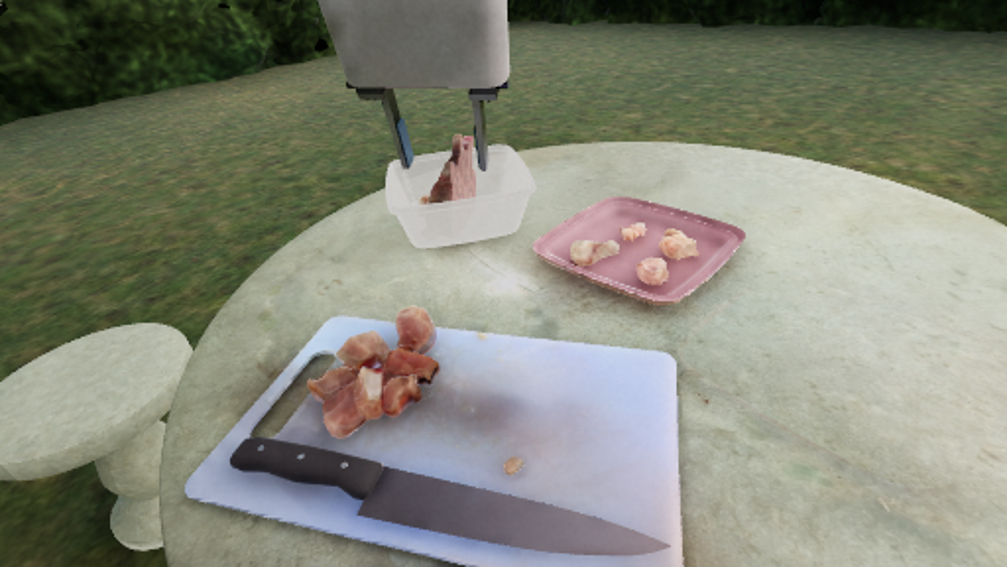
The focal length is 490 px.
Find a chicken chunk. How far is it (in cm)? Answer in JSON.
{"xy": [325, 388], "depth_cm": 36.0}
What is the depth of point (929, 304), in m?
0.411
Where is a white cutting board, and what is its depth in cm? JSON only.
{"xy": [516, 406], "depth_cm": 34.9}
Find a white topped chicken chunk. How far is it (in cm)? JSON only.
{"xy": [364, 390], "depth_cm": 34.2}
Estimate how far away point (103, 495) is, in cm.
96.7
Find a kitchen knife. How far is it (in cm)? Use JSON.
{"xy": [482, 506], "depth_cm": 28.2}
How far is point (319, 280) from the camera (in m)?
0.522
